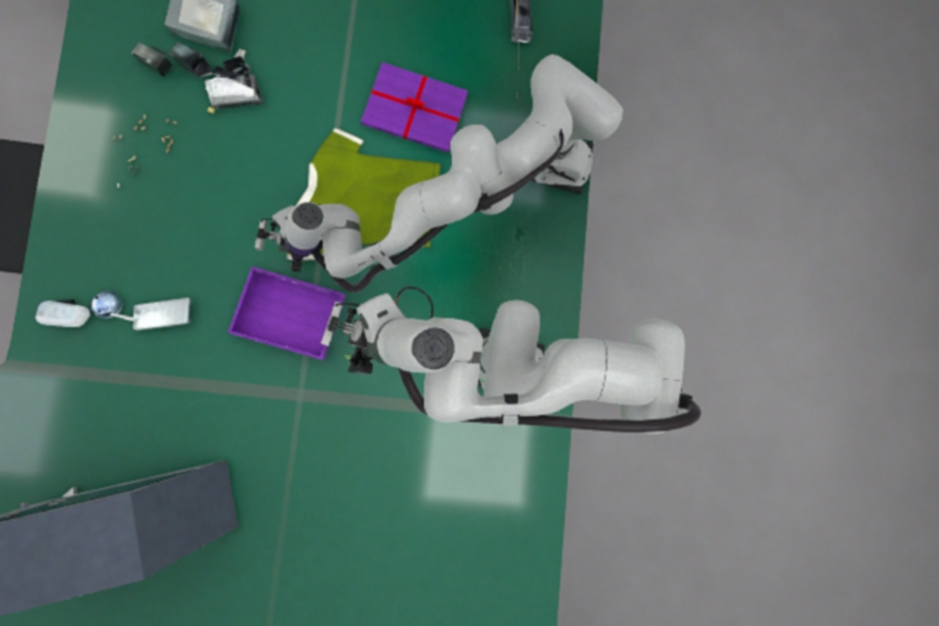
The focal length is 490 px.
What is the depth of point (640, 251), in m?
2.403
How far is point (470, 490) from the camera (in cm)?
145.7
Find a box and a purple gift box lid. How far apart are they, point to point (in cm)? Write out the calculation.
Box: pixel (269, 313), depth ≈ 146.1 cm
Purple gift box lid: pixel (427, 109), depth ≈ 157.3 cm
Difference in the image plane ≈ 79.7 cm
Depth difference = 157.3 − 146.1 = 11.2 cm
Straight-line distance = √(difference in the image plane² + depth difference²) = √(79.7² + 11.2²) = 80.5 cm
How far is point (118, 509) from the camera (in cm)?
109.0
